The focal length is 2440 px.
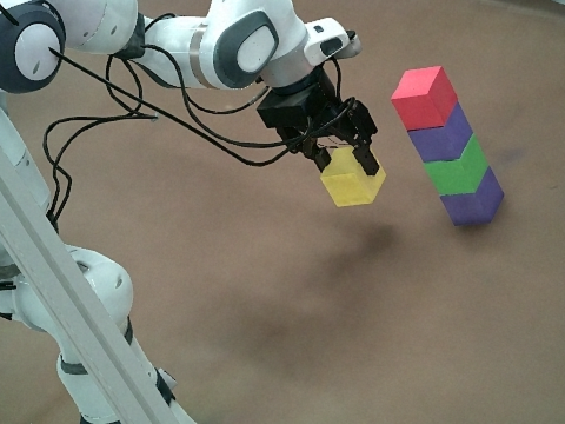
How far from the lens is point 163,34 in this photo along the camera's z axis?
3288 millimetres

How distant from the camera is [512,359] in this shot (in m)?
3.17

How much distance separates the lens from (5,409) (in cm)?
361.2

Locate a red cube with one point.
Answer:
(418, 93)

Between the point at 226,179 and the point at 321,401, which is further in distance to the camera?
the point at 226,179

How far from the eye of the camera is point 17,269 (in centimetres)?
304.4

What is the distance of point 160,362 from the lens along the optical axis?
3526mm

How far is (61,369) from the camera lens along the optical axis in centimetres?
314.4

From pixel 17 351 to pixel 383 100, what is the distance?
2.254ft

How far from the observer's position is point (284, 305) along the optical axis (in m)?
3.50

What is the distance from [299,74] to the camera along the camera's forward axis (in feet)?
10.90

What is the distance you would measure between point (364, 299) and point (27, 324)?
1.798 feet

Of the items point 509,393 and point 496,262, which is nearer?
point 509,393

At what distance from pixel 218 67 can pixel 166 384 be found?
16.65 inches

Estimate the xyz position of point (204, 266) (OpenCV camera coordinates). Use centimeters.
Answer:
(-11.8, 8.2, 367.0)

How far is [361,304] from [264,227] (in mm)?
316

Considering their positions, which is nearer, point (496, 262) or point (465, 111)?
point (496, 262)

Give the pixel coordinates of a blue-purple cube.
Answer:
(469, 214)

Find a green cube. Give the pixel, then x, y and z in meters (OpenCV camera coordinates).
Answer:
(471, 171), at (0.263, -0.056, 3.393)

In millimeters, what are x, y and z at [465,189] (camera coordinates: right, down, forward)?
(255, -32, 3402)
